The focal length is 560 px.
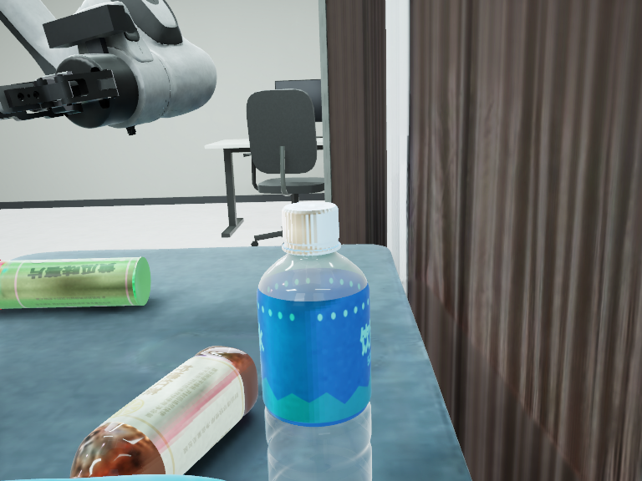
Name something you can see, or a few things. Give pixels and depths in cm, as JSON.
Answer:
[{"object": "clear water bottle", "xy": [325, 434], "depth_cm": 29.8}, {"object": "brown bottle", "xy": [176, 433], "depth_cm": 38.6}, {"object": "green chip tube", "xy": [83, 285], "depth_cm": 74.9}]

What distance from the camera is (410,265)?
117.5 centimetres

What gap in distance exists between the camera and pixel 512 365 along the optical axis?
0.966 meters

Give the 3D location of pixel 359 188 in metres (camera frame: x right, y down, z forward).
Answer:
(0.096, -0.129, 1.387)

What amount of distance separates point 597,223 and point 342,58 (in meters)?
0.855

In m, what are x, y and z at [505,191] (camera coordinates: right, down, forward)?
(0.302, -0.080, 0.923)

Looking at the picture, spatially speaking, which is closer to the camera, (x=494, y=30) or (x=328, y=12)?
(x=494, y=30)

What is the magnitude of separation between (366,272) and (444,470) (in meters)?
0.505

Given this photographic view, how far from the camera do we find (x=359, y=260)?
3.187 ft

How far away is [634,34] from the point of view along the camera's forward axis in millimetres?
705

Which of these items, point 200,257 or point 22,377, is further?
point 200,257

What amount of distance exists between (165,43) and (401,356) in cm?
45.8

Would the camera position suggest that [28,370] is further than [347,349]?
Yes

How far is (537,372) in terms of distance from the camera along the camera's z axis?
3.020ft

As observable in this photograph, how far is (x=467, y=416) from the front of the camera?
42.72 inches

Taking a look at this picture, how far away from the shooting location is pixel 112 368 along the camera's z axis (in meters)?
0.594

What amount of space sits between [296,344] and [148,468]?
0.153 metres

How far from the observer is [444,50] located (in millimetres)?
1001
